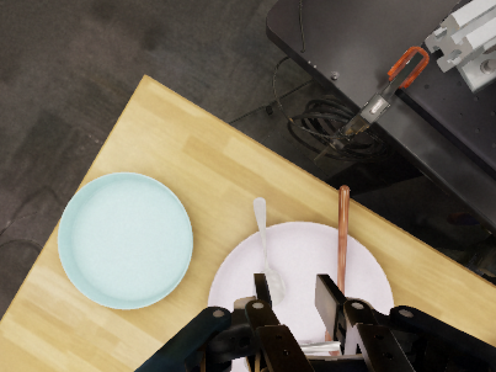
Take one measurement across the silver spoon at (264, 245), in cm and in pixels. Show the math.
Real size ~ 14.7 cm
Edges: (254, 199), (278, 304)
Apparent size = sqrt((278 - 254)**2 + (304 - 199)**2) = 108 px
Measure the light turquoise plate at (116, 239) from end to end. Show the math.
Real size ~ 18.8 cm
Edges: (125, 172), (125, 309)
Apparent size = 309 - 172 = 137 px
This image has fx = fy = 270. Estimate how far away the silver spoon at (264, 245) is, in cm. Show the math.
Distance from the camera = focal length * real size / apparent size = 270 * 14.7 / 108 = 36.8 cm
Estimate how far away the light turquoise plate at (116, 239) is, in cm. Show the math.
Distance from the camera = focal length * real size / apparent size = 270 * 18.8 / 137 = 37.1 cm
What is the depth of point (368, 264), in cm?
36.3
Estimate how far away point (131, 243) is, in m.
0.383
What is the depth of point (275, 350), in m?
0.087
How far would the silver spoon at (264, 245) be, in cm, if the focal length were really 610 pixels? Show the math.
Distance from the camera = focal length * real size / apparent size = 610 * 14.7 / 108 = 83.0 cm
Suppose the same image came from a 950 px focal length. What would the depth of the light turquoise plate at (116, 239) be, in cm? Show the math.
Distance from the camera = focal length * real size / apparent size = 950 * 18.8 / 137 = 130.4 cm
